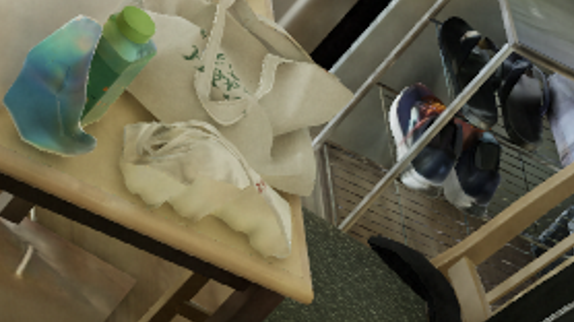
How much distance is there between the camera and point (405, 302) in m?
4.940

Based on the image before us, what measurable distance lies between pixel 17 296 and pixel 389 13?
1177mm

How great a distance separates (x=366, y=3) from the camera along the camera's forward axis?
5851mm

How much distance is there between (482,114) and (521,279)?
77.5cm

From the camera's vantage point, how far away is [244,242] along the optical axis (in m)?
4.203

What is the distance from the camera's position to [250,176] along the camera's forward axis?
4.119 metres

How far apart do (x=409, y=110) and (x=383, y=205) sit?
324 millimetres

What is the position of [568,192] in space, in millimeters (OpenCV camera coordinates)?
(486, 55, 4897)

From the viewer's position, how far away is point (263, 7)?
4688 millimetres

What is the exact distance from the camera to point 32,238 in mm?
5208

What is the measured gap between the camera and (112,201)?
4071 millimetres

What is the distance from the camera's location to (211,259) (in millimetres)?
4154

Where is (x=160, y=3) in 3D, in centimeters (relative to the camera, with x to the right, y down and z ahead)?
(-19.3, -24.0, 430.3)

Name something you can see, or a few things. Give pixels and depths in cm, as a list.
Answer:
- blue package [48,93]: 394.6 cm
- crumpled whitish bag [190,155]: 408.2 cm
